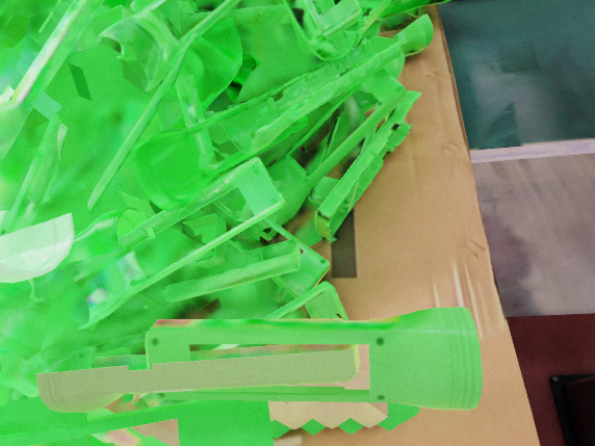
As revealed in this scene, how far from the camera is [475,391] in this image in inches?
8.18

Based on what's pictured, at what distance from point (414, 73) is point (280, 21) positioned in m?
0.19

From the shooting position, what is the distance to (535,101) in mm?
529

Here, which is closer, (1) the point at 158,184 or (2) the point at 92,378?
(2) the point at 92,378

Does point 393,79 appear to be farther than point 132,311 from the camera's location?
Yes

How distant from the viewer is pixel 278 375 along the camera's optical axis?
0.714ft

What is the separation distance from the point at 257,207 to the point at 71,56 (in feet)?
0.67

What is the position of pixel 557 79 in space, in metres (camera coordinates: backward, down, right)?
(-0.539, -0.175, 0.317)

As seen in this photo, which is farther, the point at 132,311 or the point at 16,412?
the point at 132,311

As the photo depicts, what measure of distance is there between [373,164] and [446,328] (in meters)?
0.26

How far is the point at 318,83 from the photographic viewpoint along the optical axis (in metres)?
0.39

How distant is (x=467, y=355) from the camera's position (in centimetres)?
20.8

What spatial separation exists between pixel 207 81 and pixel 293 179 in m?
0.11

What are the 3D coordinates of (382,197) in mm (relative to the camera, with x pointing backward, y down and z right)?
(-438, -26, 84)

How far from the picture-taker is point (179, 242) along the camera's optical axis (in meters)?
0.35

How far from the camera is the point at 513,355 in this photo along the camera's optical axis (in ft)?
1.13

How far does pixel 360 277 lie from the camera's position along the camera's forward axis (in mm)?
394
